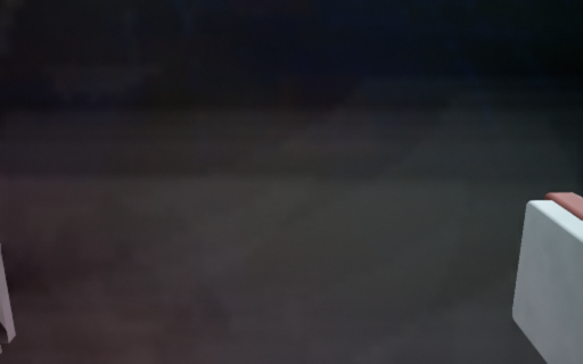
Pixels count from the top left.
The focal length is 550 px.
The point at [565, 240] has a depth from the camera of 2.5 in.
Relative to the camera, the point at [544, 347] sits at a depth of 2.7 in.
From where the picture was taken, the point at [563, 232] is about 2.5 in away.
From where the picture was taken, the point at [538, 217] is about 2.8 in away.
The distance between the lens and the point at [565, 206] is 2.7 in.
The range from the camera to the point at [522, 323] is 3.0 in.
